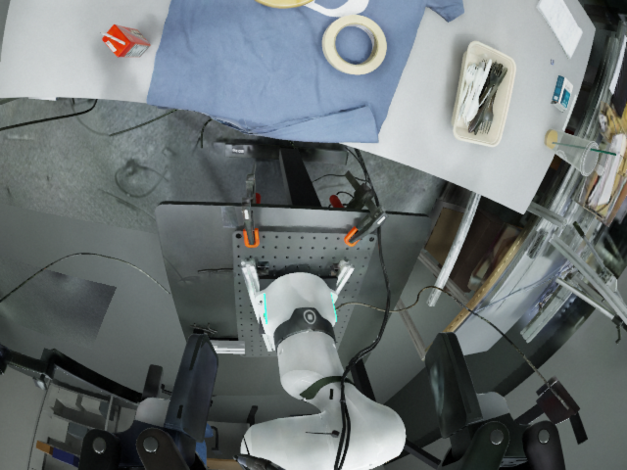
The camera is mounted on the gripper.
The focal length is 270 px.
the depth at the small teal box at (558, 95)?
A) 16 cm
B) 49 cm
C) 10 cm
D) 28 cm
B) 49 cm
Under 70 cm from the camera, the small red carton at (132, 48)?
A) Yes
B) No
A) Yes
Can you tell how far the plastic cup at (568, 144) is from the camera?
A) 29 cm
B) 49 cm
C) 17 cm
B) 49 cm
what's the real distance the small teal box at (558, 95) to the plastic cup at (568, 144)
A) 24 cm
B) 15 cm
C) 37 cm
B) 15 cm
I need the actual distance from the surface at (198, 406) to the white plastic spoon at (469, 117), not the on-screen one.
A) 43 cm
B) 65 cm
B) 65 cm
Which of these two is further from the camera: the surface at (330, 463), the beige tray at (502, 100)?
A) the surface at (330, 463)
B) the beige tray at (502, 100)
B) the beige tray at (502, 100)
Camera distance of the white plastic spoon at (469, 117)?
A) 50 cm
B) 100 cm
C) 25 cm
A) 50 cm
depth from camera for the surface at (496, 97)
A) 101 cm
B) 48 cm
B) 48 cm
